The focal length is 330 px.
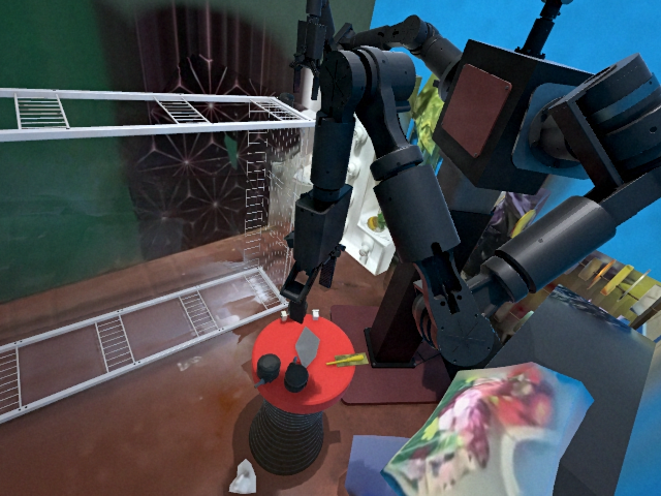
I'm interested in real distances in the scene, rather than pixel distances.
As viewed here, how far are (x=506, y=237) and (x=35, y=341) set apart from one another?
176.0cm

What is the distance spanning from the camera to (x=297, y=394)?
29.12 inches

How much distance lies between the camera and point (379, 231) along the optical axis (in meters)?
1.72

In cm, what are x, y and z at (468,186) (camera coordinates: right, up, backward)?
(36.3, 16.1, -85.0)

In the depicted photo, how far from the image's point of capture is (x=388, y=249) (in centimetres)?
172.6

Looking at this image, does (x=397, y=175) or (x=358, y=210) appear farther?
(x=358, y=210)

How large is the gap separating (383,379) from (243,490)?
0.59 meters

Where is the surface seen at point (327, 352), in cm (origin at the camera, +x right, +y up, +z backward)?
(-0.6, -26.7, -83.8)

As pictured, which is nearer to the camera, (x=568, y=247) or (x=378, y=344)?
(x=568, y=247)

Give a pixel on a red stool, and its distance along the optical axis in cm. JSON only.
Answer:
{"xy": [277, 432], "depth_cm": 92.0}

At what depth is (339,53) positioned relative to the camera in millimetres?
334

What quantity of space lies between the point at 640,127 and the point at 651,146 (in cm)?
2.6

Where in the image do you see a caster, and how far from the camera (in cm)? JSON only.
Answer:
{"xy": [272, 369], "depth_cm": 72.9}

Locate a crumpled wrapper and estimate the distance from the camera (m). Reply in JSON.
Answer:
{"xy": [246, 482], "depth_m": 0.959}

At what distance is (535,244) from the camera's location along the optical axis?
404 mm

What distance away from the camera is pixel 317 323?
90.5cm

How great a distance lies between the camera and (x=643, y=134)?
37.1cm

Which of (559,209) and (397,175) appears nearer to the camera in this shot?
(397,175)

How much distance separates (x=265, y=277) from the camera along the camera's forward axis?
5.306 ft

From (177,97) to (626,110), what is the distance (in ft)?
3.52
